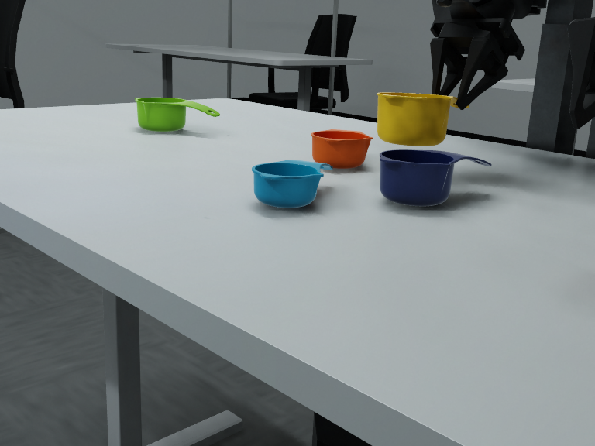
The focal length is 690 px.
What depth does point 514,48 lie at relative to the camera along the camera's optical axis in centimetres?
81.5

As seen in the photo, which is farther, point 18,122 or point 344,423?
point 18,122

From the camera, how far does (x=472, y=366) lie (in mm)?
355

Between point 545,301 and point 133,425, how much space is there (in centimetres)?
108.6

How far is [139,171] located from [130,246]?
27.2 centimetres

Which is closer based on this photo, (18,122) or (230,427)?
(18,122)

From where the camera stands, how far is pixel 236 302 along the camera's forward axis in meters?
0.423

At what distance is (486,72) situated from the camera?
827 mm

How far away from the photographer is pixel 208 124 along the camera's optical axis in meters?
1.153

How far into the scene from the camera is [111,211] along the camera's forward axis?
1.994 feet

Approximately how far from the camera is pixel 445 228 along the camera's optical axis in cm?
60.1

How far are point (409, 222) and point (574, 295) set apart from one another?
185 millimetres

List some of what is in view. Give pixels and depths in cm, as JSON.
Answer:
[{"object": "dark blue measuring cup", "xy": [406, 169], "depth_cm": 65.2}, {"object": "yellow measuring cup", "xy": [422, 121], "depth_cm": 74.0}, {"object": "orange measuring cup", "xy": [349, 145], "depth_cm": 81.9}, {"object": "light blue measuring cup", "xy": [280, 188], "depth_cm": 62.6}, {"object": "green measuring cup", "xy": [160, 111], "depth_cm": 103.4}]

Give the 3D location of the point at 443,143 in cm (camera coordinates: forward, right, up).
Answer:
(106.2, 22.6, 12.3)

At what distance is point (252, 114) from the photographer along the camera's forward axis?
1307mm

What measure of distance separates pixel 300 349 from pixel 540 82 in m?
0.824

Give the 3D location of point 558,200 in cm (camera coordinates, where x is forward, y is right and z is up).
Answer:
(72.6, 27.7, 2.4)

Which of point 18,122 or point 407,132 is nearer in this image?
point 407,132
